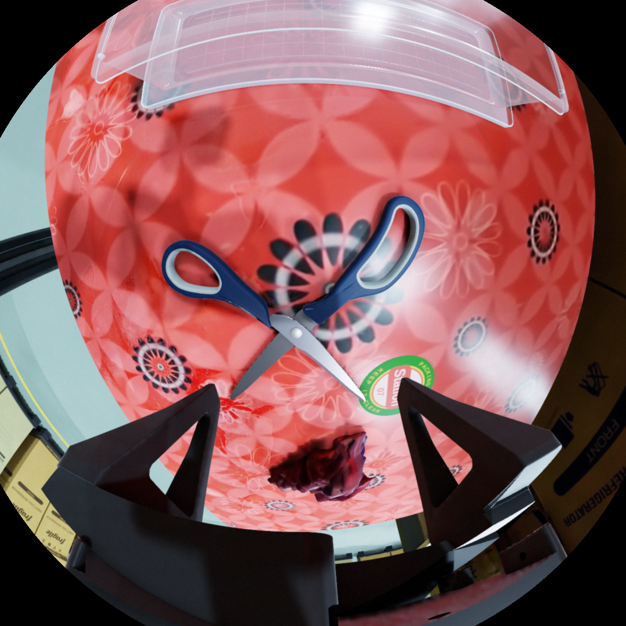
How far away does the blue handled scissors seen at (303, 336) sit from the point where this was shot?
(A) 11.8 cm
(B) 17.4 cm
B

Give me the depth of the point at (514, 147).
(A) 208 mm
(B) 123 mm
B

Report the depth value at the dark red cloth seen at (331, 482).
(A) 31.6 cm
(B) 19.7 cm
B

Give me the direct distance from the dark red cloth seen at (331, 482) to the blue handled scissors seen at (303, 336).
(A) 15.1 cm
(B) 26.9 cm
A

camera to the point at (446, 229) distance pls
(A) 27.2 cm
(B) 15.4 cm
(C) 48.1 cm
B

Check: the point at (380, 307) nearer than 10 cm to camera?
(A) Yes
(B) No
B

